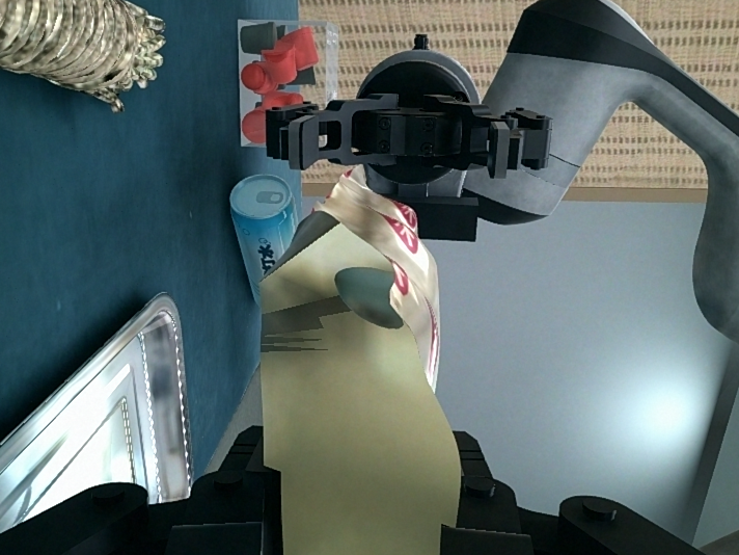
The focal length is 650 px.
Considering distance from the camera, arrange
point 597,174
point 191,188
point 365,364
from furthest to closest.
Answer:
1. point 597,174
2. point 191,188
3. point 365,364

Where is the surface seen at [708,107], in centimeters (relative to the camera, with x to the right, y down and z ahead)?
(24.7, -12.4, 48.0)

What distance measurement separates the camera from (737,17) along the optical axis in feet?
3.214

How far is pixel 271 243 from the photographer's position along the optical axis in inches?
22.63

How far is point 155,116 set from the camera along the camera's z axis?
0.407 meters

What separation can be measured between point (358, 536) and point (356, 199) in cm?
11.0

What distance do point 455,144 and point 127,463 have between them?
26.8 cm

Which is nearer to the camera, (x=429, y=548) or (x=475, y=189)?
(x=429, y=548)

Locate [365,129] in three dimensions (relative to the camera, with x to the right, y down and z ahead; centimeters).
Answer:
(-0.2, -8.0, 35.4)

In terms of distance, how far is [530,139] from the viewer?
1.069ft

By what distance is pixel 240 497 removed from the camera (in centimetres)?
10.6

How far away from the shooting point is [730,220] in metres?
0.504

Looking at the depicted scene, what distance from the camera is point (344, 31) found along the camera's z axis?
1.051 metres

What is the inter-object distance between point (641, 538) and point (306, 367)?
5.7 centimetres

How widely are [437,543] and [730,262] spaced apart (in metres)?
0.488

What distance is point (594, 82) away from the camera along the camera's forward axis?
47.3 centimetres

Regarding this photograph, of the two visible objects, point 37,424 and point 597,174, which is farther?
point 597,174
